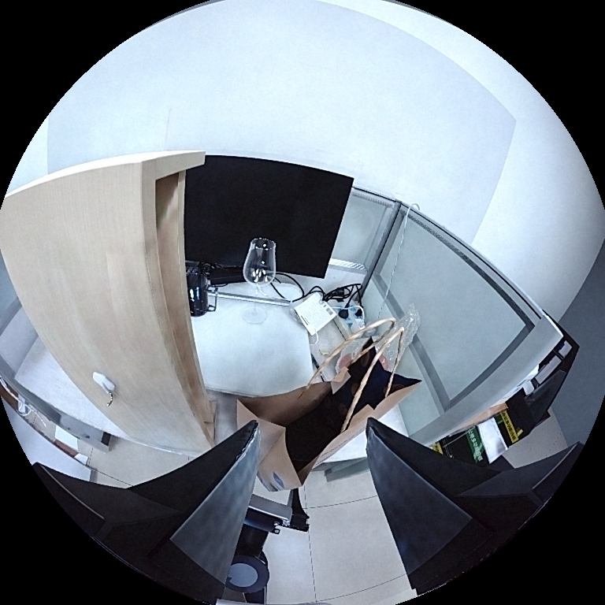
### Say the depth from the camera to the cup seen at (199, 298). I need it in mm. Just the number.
518

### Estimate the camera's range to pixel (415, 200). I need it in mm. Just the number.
668

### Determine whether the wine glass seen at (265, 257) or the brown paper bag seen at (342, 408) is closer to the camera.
brown paper bag

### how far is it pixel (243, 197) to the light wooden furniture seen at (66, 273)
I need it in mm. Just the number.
495

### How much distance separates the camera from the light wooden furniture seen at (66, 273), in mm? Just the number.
87

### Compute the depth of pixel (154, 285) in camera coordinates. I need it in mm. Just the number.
111

